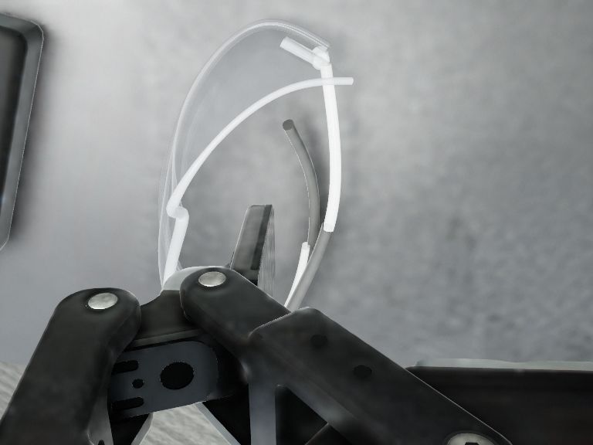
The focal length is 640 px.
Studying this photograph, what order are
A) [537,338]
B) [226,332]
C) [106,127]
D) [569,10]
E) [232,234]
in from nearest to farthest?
[226,332] < [569,10] < [106,127] < [232,234] < [537,338]

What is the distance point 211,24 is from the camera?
23.8 cm

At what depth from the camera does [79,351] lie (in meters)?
0.10

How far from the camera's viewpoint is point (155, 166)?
0.871 ft

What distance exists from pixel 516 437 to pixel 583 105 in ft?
0.66

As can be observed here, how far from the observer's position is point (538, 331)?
303 millimetres

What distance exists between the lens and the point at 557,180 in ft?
0.87

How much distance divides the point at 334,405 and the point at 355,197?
19.4cm

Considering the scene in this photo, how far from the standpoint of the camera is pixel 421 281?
0.954ft

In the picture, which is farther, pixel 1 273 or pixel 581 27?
pixel 1 273

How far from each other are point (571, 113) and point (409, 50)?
70 mm

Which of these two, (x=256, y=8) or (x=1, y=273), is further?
(x=1, y=273)

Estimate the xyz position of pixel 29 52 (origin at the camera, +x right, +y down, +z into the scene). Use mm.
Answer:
(-95, -61, 227)

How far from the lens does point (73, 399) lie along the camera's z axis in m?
0.09

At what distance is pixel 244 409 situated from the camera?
0.12 m

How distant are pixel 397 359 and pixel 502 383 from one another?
22.5cm

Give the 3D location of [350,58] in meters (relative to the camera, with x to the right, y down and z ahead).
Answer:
(0.020, -0.062, 0.243)

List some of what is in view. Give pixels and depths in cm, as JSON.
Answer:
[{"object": "clear safety glasses", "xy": [264, 58], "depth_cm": 21.4}]
